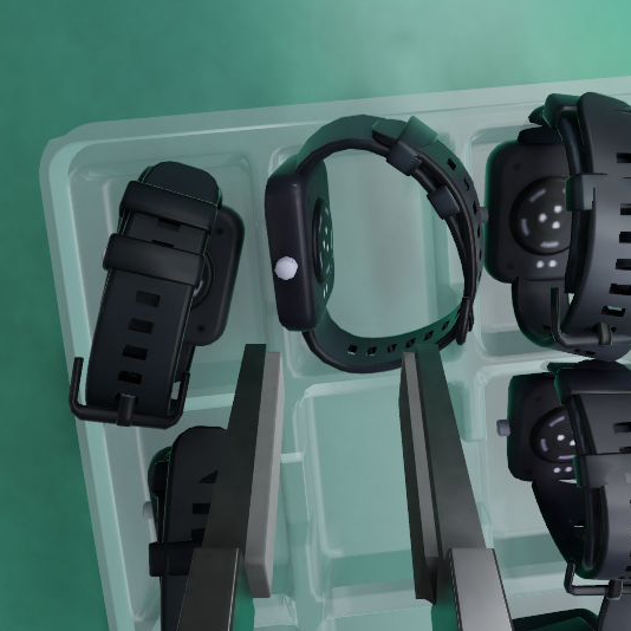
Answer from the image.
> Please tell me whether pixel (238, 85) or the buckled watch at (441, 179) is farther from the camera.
pixel (238, 85)
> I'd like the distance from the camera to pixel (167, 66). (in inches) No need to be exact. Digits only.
8
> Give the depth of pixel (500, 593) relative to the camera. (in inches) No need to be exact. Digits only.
3
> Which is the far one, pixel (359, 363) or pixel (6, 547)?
pixel (6, 547)
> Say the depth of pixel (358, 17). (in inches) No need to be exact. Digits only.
8
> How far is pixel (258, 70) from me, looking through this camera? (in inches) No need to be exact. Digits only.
8
